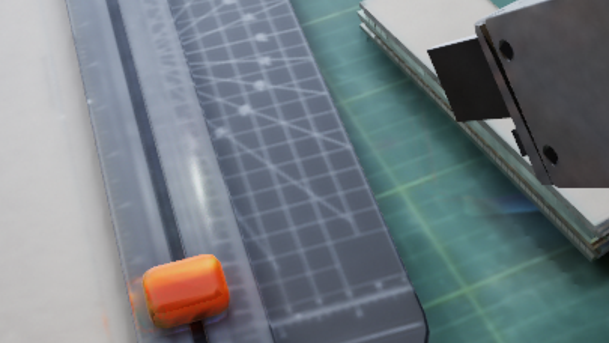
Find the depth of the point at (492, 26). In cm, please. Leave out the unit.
24.5
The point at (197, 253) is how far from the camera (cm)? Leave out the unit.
36.0
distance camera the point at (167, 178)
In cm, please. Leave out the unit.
38.3
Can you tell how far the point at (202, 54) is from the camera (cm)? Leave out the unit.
43.0
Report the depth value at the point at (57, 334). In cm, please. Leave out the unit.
35.7
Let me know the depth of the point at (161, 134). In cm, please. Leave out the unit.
39.7
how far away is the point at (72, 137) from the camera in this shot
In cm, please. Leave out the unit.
41.8
